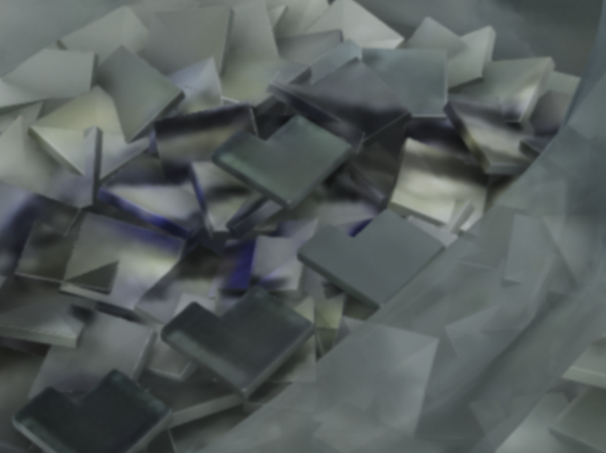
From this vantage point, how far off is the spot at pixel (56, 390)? That's 26.7 centimetres.
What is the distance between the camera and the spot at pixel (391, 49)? I'd say 32.7 centimetres.
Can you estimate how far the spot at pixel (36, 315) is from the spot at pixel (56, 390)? roughly 2.0 centimetres
